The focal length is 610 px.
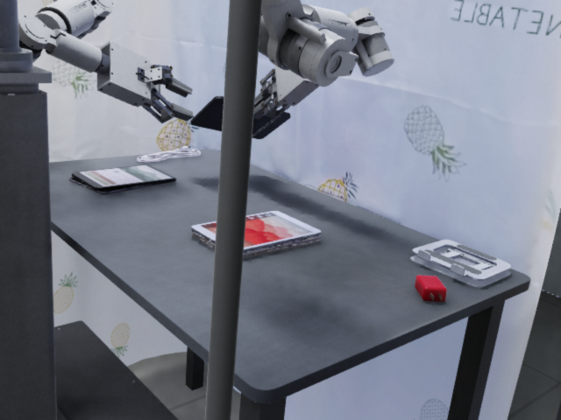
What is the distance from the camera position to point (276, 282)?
93.2cm

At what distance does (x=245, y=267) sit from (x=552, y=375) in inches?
64.20

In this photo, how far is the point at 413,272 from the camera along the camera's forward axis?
1.015 metres

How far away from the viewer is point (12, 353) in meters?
0.942

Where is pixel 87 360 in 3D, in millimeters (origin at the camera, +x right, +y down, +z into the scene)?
(-398, 311, 1256)

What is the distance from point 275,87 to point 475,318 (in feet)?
1.948

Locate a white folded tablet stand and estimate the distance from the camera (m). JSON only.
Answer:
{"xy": [470, 269], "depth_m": 1.005}

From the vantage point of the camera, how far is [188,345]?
76.7 centimetres

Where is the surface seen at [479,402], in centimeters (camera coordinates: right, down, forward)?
(36.4, 35.2, 111.5)

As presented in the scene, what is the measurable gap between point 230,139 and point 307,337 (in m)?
0.417

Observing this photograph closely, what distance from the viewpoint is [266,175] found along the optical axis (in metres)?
1.520

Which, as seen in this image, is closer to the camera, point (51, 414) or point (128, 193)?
point (51, 414)

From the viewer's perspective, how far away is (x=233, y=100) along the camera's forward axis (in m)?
0.422

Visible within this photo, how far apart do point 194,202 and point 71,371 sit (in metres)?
0.416

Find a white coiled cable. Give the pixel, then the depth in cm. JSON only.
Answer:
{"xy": [186, 153], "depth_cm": 161.6}

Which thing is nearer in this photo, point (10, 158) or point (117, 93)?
point (10, 158)

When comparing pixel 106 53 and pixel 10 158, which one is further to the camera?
pixel 106 53

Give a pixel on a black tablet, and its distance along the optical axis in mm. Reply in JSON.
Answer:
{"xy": [141, 186], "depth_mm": 1323}

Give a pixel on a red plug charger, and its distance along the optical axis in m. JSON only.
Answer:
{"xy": [428, 287], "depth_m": 0.905}

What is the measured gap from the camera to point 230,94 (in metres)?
0.422

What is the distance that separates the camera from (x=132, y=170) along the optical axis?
140.8 centimetres
